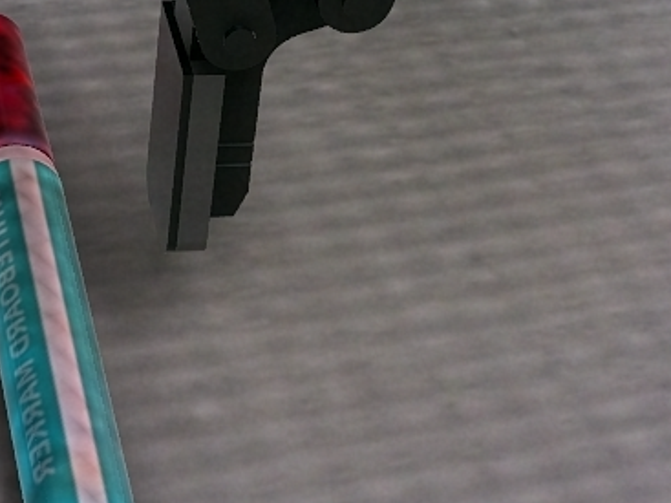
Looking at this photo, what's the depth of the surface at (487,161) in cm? 43.5
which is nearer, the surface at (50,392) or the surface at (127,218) surface at (50,392)
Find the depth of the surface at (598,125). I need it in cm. 45.0
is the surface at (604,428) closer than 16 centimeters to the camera no
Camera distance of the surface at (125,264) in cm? 39.7
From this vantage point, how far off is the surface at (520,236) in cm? 41.6
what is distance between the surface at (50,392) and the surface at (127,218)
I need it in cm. 7.1
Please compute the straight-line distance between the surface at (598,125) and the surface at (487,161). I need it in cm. 2.9
